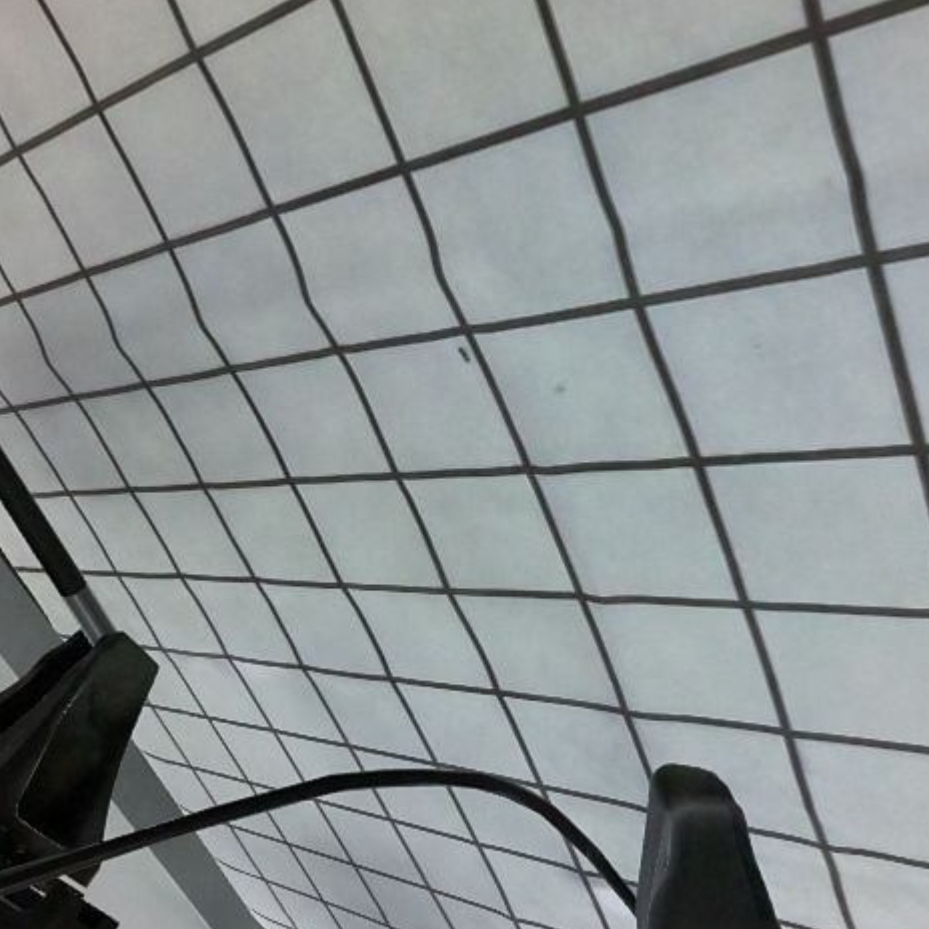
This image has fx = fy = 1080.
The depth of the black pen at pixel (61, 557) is 13.5 inches.
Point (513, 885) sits 11.8 inches from the gripper's fingertips.
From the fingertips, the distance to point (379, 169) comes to 7.1 inches.
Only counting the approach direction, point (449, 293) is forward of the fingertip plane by 5.9 inches.
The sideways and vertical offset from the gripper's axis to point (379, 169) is 2.6 inches left and 2.7 inches up.
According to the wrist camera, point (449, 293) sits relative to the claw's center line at 1.6 inches up.
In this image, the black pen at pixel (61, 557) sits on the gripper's left.
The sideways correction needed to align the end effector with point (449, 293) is 1.9 inches left.
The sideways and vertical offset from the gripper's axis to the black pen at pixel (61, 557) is 6.9 inches left and 2.0 inches down.
